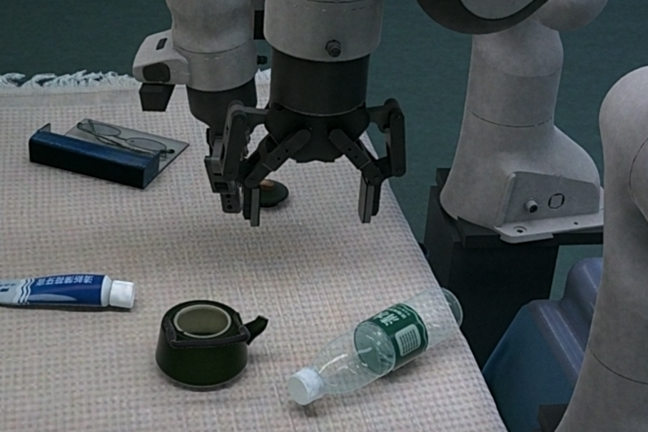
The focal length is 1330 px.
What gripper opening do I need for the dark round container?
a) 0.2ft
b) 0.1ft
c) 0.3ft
c
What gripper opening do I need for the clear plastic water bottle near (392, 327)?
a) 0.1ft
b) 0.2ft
b
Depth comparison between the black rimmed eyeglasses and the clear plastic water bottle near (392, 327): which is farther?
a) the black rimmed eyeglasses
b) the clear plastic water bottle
a
